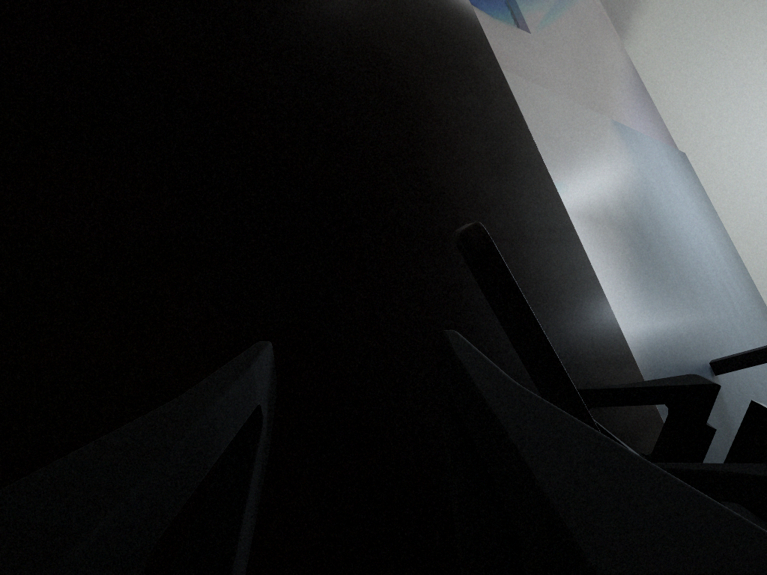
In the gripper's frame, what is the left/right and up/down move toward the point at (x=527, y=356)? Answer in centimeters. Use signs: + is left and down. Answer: [-5.9, 4.3]
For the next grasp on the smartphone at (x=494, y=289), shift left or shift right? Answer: right
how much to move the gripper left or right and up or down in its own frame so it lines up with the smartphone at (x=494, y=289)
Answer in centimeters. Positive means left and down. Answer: [-4.6, 2.0]
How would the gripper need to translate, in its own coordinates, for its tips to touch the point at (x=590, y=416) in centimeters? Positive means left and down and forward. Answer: [-8.1, 6.0, 4.0]
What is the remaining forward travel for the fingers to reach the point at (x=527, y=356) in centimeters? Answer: 5.3
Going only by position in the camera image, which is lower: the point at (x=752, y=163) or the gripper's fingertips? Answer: the gripper's fingertips
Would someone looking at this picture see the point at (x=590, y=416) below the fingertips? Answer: yes
